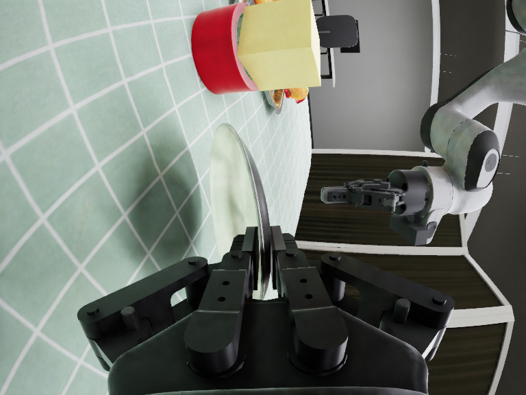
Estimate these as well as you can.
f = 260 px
Report fingertip-to-yellow cube range. A rough figure will do. Distance is 17 cm.
Report fingertip-to-red tape roll range. A rough figure will do. Distance is 17 cm.
